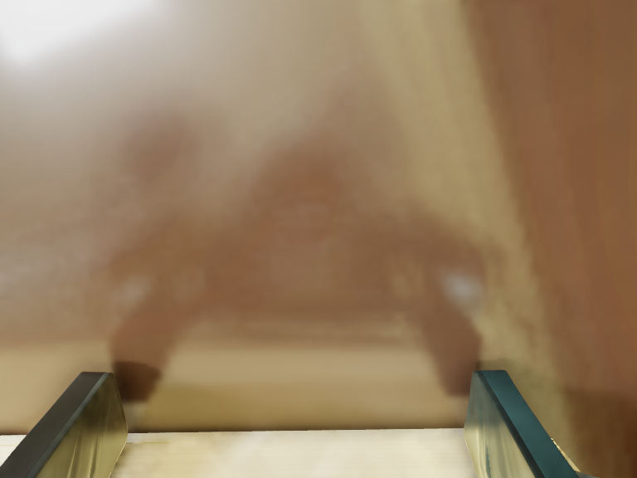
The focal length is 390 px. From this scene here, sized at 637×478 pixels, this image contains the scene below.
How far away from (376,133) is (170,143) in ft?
0.13

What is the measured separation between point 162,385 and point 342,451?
0.05 metres

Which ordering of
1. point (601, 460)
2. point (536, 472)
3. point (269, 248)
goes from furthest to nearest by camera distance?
point (601, 460) > point (269, 248) > point (536, 472)

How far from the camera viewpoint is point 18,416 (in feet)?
0.34

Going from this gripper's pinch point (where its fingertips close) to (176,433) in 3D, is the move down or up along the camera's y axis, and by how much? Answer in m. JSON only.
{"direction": "down", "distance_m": 0.017}

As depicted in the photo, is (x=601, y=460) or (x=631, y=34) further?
(x=601, y=460)

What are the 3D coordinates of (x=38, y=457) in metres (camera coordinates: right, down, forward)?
(-0.049, 0.038, 0.068)

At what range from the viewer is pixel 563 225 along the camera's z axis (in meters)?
0.09

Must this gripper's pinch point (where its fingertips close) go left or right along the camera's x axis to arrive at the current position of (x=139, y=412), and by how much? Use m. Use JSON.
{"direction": "left", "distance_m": 0.042}

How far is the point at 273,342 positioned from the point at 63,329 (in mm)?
50

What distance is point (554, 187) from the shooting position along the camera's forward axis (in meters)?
0.08

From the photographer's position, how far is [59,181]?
80 millimetres

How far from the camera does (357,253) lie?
0.284 ft

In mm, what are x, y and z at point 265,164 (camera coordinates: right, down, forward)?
(-11, -15, 79)

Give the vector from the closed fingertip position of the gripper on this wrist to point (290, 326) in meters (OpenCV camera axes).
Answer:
(-0.001, -0.014, -0.013)

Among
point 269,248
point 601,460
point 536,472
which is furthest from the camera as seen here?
point 601,460

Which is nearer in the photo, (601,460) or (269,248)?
(269,248)

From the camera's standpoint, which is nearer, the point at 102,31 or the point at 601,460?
the point at 102,31

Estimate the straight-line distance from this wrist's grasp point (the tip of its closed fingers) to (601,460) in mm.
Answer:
91

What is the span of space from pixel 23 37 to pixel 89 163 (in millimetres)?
24

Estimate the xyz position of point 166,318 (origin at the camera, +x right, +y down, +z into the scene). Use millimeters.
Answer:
(-36, 19, 92)

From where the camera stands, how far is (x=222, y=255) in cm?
8.6

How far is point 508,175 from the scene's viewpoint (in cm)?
8.1

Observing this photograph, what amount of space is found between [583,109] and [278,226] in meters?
0.07

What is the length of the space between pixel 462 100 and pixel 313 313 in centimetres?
5.5

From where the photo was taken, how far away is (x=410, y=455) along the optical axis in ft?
0.32

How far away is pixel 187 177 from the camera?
0.08 metres
